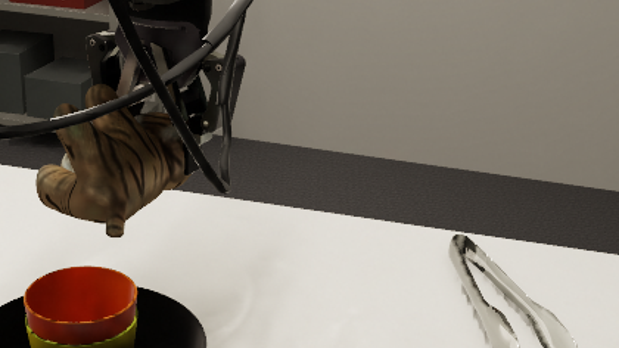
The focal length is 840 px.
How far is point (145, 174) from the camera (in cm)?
63.1
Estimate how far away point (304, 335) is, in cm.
74.4
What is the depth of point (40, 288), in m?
0.595
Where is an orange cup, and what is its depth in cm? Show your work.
Pixel: (50, 311)
Endpoints: (25, 305), (135, 305)
Apparent size = 135 - 25 = 110 px
Physical size ≈ 7.8 cm
Depth = focal length × physical size / apparent size = 840 × 7.8 / 110 = 59.6 cm
